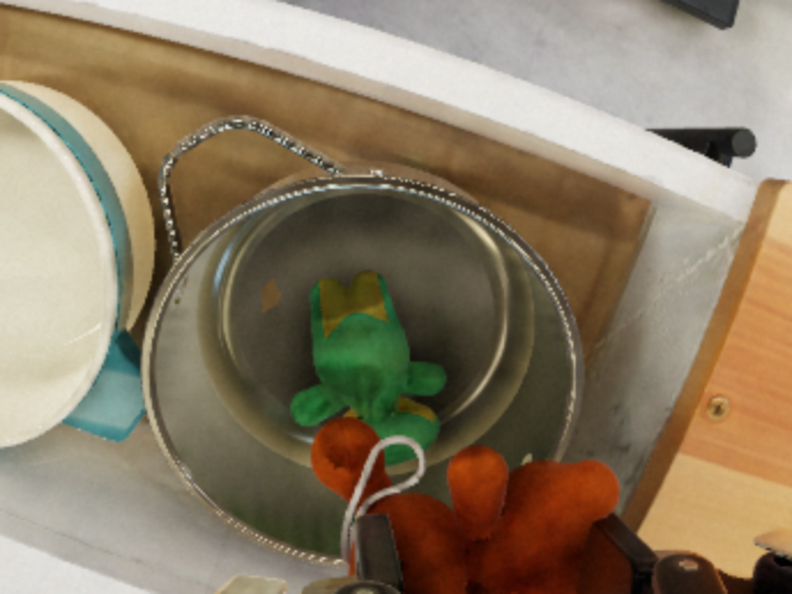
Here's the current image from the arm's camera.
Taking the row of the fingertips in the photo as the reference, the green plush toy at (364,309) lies above it.
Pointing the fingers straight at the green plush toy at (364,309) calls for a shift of 2.3 centimetres left and 4.3 centimetres up.
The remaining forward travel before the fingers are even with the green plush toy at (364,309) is 9.0 centimetres.
